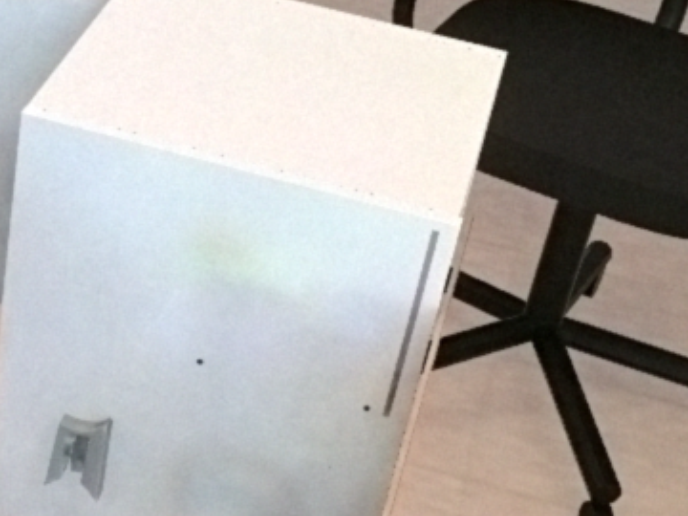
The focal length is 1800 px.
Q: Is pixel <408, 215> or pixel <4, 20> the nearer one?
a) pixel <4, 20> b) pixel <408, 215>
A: b
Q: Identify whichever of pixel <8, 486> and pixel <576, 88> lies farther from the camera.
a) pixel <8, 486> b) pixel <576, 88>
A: b
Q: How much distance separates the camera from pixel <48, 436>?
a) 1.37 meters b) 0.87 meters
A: a
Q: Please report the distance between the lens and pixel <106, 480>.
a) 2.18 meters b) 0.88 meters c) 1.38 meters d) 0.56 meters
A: c
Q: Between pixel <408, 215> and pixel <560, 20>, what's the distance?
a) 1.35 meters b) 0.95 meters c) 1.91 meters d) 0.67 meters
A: a
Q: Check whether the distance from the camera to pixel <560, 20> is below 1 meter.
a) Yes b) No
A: b
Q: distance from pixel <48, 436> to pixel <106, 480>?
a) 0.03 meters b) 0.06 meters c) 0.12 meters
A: b
